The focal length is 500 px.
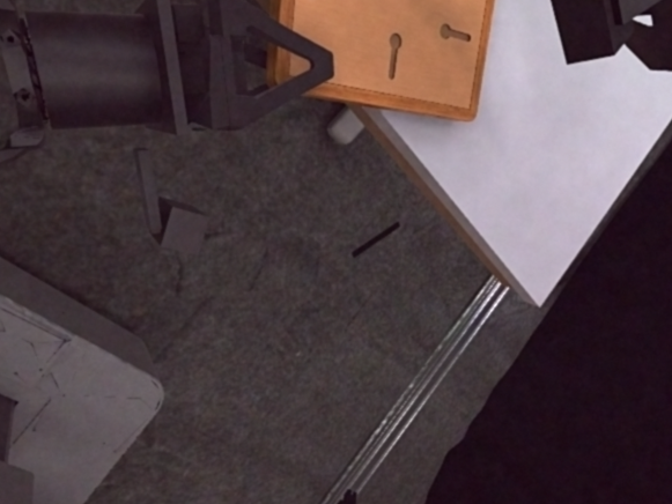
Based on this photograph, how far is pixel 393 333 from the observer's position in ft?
4.584

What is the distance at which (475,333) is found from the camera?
4.923ft

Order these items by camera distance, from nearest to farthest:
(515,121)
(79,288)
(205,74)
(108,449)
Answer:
(205,74) < (515,121) < (108,449) < (79,288)

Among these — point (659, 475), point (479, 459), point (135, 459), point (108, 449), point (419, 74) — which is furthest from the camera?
point (479, 459)

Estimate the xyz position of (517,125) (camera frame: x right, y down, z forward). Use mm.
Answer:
(166, -115, 450)

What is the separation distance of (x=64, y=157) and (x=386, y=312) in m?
0.838

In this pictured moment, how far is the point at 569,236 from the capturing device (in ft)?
1.714

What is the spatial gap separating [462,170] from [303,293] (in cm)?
83.8

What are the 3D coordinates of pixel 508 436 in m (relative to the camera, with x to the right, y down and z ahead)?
(0.544, 0.581, 1.532)

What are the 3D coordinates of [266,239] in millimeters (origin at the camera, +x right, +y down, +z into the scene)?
(-157, -27, 1152)

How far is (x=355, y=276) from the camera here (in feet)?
4.238

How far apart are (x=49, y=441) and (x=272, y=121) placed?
72.2 cm

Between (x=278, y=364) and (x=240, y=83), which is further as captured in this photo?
(x=278, y=364)

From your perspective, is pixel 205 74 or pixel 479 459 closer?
pixel 205 74

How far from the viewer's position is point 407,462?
1.547 m

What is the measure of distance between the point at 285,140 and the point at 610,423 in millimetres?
1177

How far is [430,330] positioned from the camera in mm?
1462

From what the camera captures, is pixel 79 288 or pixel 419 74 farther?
pixel 79 288

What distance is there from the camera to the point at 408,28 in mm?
352

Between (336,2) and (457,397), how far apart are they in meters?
1.466

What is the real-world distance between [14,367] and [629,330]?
1542 millimetres

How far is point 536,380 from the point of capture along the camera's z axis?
158.1 cm

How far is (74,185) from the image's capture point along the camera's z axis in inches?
37.38
